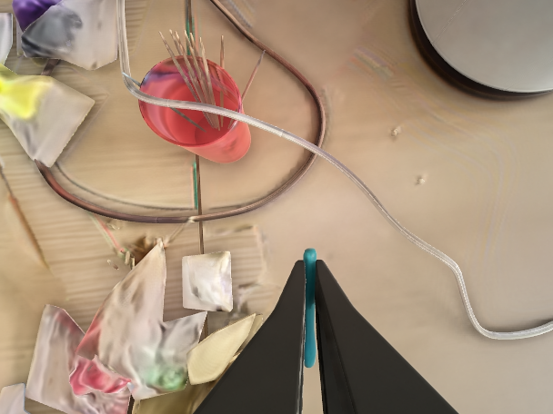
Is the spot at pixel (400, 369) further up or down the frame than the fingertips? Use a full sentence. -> In the frame, the spot at pixel (400, 369) appears further down.
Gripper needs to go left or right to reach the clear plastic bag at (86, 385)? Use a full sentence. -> To line up with the clear plastic bag at (86, 385), the gripper must shift left.
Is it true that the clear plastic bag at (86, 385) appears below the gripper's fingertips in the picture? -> Yes.
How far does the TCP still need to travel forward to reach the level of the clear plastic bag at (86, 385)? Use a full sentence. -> Ignoring sideways offset, the clear plastic bag at (86, 385) is ahead of the fingertips along the gripper's pointing direction by 10 millimeters.
